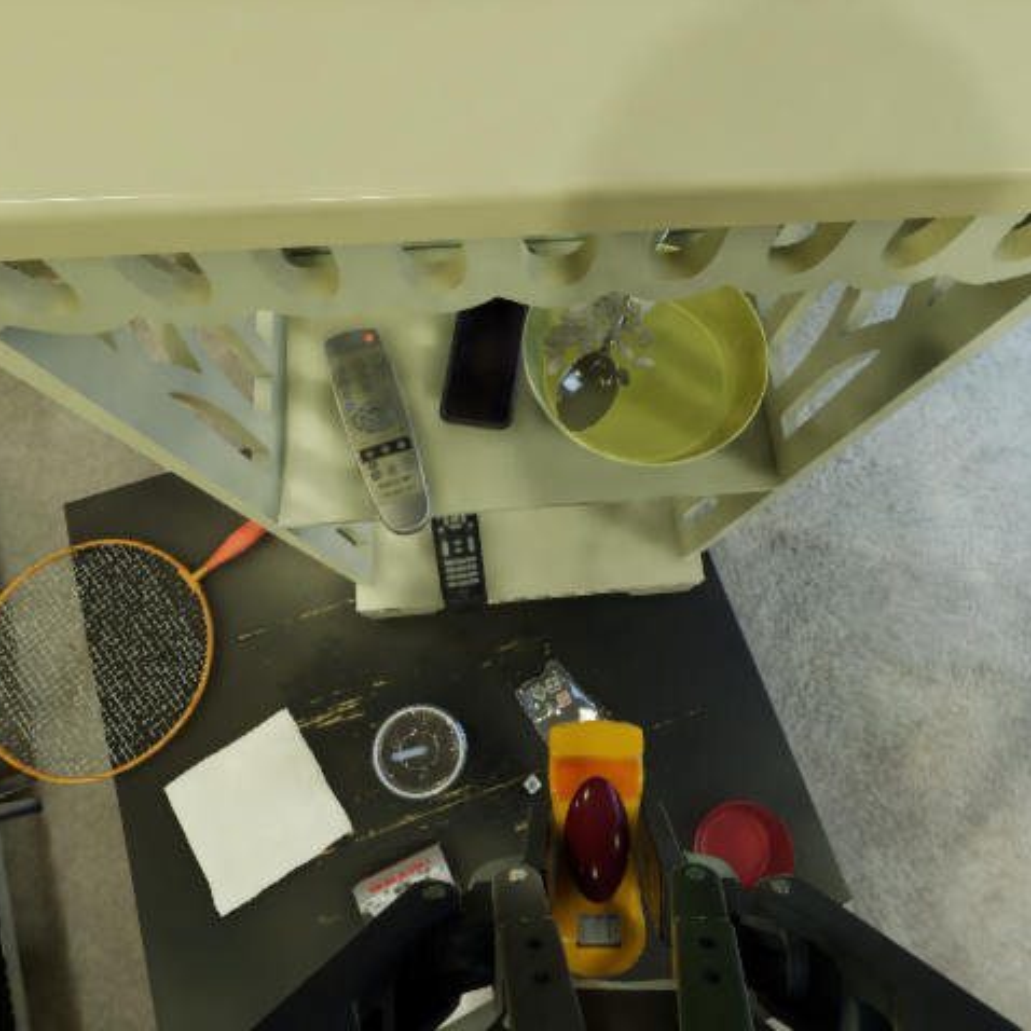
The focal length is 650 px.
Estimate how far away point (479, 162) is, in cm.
14.0
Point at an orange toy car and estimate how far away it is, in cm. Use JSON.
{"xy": [592, 941], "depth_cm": 18.2}
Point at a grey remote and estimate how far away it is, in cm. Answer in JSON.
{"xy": [395, 445], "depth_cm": 45.6}
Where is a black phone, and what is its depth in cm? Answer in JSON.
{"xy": [477, 365], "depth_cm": 47.9}
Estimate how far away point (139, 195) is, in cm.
13.4
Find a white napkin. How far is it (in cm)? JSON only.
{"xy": [253, 784], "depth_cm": 78.3}
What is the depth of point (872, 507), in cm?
132.3
